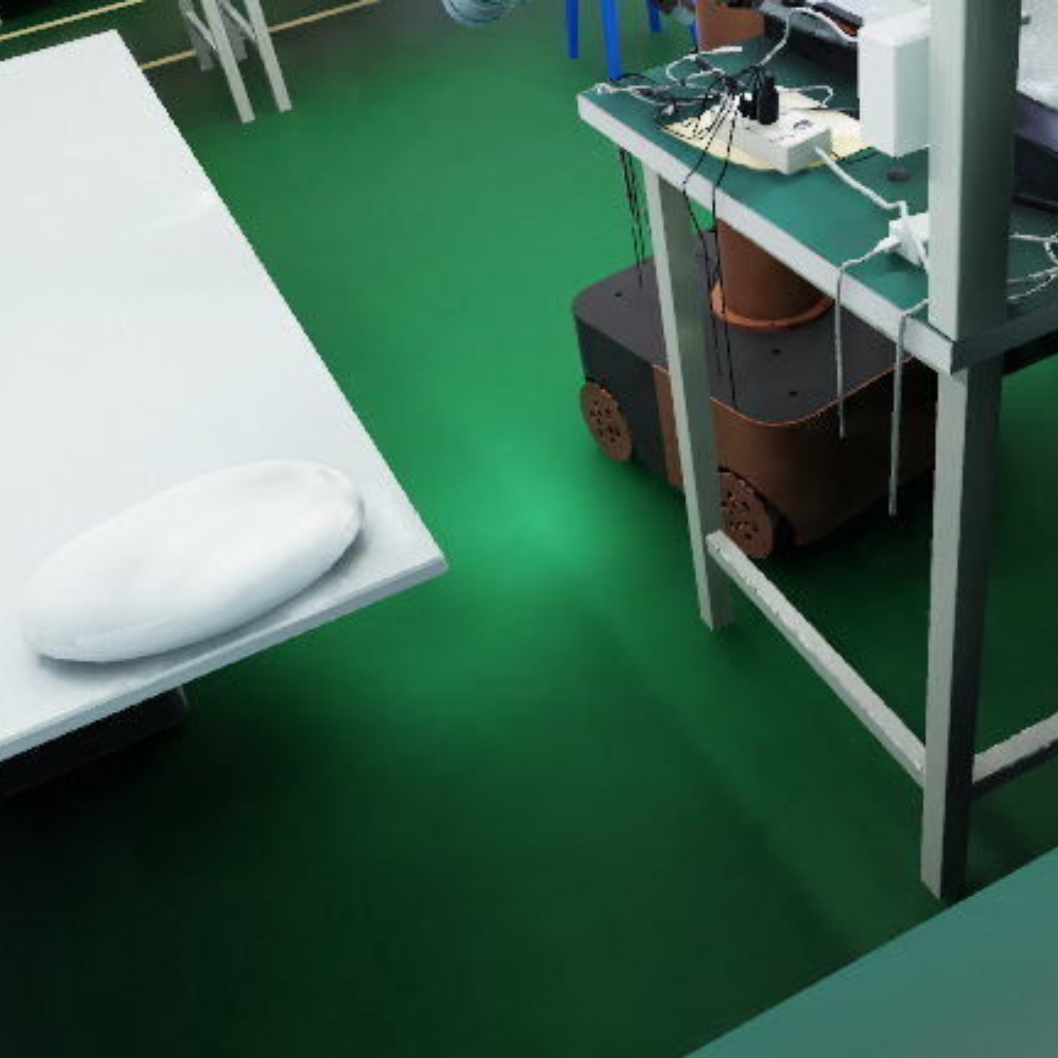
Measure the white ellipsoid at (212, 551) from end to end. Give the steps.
True span ≈ 22.0 cm
Edges: (29, 643), (352, 482)
Apparent span = sqrt((352 - 29)^2 + (643 - 482)^2) = 361 px
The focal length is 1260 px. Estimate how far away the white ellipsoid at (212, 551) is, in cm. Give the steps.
Depth = focal length * true span / apparent span = 1260 * 22.0 / 361 = 76.8 cm
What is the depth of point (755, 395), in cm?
173.8
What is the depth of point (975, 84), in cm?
79.7
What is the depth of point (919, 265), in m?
1.003
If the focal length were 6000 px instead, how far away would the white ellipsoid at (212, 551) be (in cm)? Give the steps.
Depth = focal length * true span / apparent span = 6000 * 22.0 / 361 = 365.7 cm
